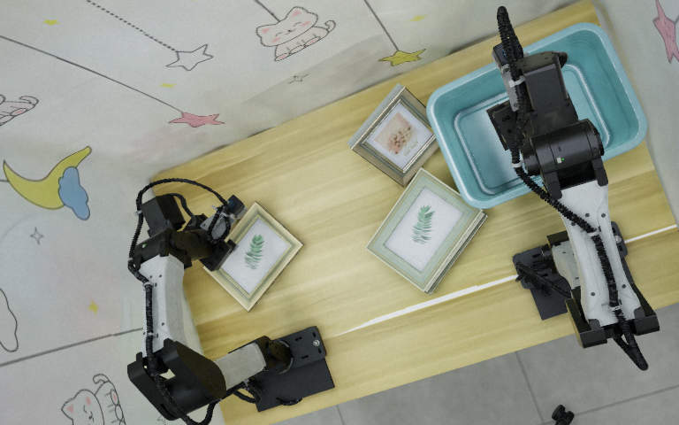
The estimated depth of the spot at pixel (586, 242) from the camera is 75 cm.
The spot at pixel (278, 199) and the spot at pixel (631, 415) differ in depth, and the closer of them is the spot at pixel (278, 199).
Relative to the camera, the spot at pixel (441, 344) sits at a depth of 129 cm.
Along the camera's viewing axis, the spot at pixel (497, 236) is 126 cm out.
